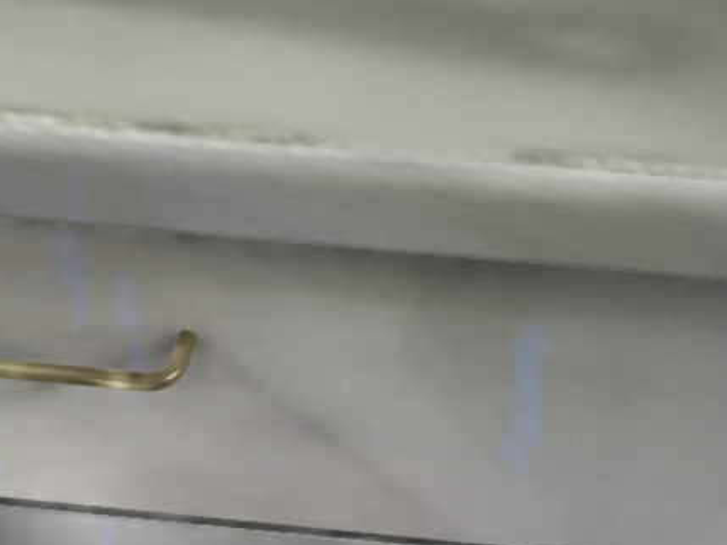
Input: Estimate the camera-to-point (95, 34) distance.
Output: 56.8 cm.
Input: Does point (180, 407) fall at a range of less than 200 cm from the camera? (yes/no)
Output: Yes.
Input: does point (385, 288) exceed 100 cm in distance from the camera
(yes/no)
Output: No.
